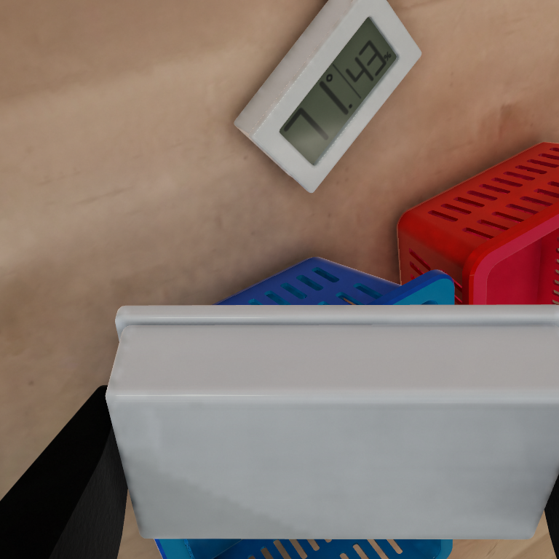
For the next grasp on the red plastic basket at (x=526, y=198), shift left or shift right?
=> right
